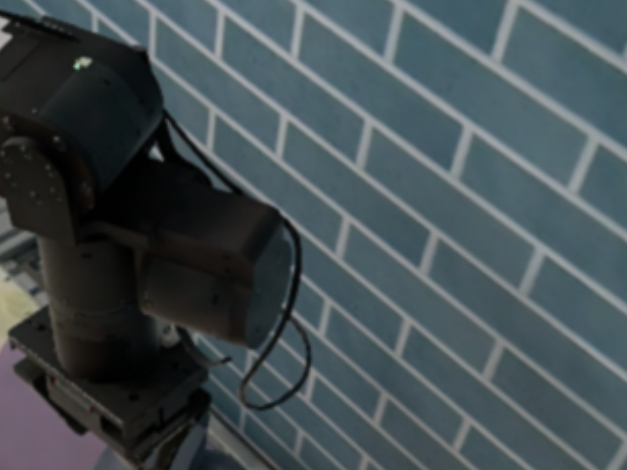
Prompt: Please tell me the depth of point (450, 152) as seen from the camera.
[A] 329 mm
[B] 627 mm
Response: [B]

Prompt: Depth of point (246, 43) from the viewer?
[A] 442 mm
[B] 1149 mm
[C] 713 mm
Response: [C]

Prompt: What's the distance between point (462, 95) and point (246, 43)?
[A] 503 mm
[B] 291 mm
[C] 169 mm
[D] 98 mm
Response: [C]

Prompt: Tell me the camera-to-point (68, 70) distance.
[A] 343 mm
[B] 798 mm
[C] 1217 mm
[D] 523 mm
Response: [D]

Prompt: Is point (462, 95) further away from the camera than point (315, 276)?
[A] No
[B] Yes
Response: [A]

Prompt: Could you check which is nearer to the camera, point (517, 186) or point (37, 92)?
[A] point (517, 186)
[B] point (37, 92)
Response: [B]

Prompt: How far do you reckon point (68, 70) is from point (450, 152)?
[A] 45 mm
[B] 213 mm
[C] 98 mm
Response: [B]

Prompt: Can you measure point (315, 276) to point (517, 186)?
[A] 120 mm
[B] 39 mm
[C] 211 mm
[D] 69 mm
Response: [C]

